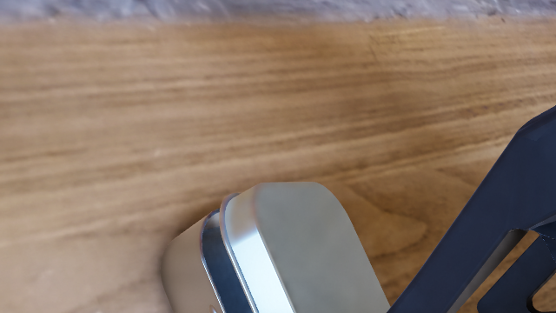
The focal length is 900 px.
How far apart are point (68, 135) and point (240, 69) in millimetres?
80

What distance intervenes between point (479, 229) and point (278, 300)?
7.7cm

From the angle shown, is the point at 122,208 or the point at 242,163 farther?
the point at 242,163

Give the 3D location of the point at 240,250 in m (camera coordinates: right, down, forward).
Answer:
(-0.010, 0.025, 0.235)

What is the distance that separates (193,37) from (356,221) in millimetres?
86

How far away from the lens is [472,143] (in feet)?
1.289

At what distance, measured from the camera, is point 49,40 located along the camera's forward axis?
270 millimetres

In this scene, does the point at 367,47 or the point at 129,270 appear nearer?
the point at 129,270

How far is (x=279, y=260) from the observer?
0.233 meters

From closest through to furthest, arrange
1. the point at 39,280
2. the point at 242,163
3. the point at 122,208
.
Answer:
the point at 39,280 < the point at 122,208 < the point at 242,163

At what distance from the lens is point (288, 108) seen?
326 millimetres

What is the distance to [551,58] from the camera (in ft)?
1.578

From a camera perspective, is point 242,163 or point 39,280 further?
point 242,163

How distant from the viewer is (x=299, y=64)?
34.1cm

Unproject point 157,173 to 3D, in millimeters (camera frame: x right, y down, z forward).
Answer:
(-36, 5, 273)

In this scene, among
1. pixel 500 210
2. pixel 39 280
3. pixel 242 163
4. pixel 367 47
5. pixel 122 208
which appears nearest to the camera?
pixel 500 210

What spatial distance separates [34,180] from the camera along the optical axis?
0.803 ft

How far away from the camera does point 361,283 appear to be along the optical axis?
10.60 inches

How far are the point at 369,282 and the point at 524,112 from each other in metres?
0.194

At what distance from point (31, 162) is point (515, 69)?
27.9 cm

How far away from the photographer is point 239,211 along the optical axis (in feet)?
0.782

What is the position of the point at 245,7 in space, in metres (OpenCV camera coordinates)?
(-0.012, -0.056, 0.337)

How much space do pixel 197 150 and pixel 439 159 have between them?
12.4 cm
